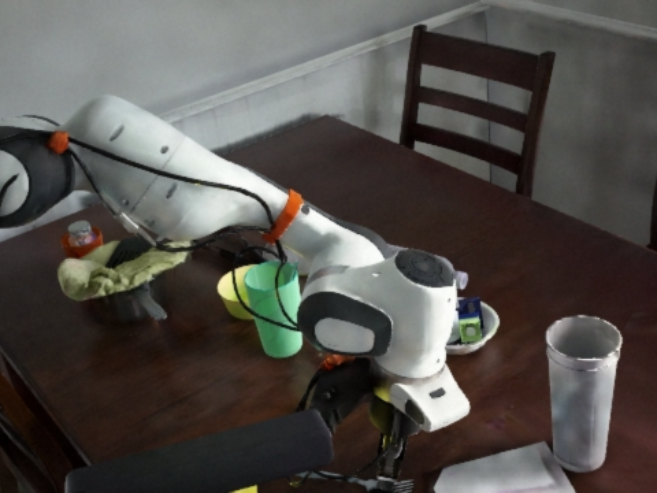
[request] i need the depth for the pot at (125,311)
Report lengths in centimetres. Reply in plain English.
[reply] Measured from the camera, the pot at (125,311) is 161 cm away.
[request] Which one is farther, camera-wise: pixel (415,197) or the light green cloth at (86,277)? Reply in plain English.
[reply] As for pixel (415,197) and the light green cloth at (86,277), the farther away is pixel (415,197).
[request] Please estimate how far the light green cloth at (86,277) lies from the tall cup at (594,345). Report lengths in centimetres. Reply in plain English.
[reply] Straight-line distance, the light green cloth at (86,277) to the tall cup at (594,345): 88 cm.
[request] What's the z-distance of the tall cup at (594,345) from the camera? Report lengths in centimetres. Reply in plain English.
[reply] The tall cup at (594,345) is at a depth of 117 cm.
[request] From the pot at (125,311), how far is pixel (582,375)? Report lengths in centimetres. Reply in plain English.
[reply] The distance from the pot at (125,311) to pixel (582,375) is 84 cm.
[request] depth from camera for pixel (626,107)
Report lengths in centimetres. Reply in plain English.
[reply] The distance from the camera to pixel (626,107) is 230 cm.
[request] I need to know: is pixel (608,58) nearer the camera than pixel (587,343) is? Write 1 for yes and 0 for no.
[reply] 0
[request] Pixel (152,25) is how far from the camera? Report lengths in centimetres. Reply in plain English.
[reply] Pixel (152,25) lies at roughly 201 cm from the camera.
